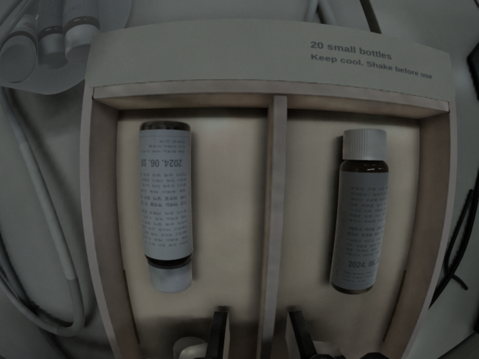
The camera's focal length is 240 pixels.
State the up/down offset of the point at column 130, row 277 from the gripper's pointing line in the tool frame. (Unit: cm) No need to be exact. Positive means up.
2
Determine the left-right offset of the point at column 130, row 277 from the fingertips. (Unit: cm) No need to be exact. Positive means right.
-7
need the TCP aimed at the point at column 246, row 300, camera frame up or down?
up
